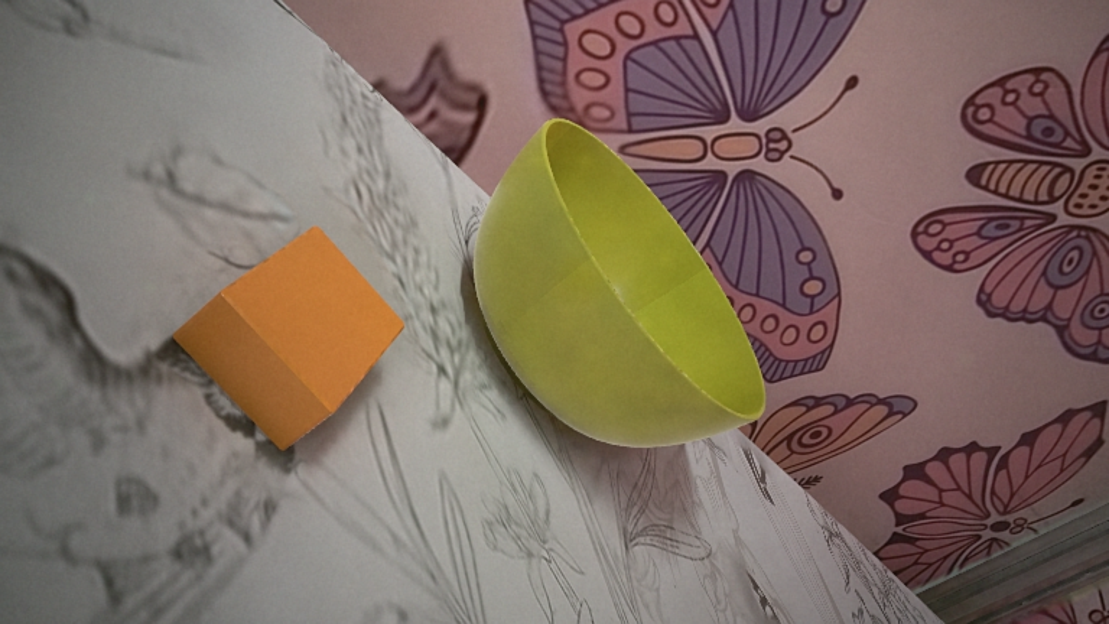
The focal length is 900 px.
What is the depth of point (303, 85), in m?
0.279
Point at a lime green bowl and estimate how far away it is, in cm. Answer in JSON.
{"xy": [618, 289], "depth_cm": 33.6}
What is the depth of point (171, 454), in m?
0.158
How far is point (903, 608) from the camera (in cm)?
48.3
